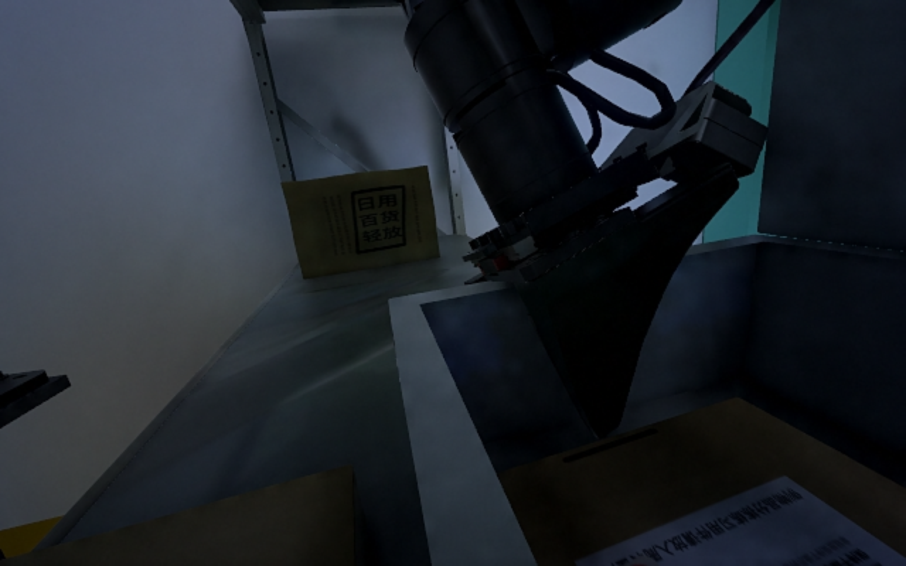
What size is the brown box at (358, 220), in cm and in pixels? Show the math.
Real size ≈ 24.5 cm
Opposite edges: (291, 231), (434, 208)
Size in the image = √((434 − 291)² + (231 − 208)²) = 145 px
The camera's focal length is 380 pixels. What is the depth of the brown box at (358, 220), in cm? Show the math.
Depth = focal length × real size ÷ size in the image = 380 × 24.5 ÷ 145 = 64.2 cm
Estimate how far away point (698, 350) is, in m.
0.216
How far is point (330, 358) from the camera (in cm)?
33.3
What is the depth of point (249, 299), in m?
0.937
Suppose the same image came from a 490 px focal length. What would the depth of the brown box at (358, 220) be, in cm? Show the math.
Depth = focal length × real size ÷ size in the image = 490 × 24.5 ÷ 145 = 82.8 cm
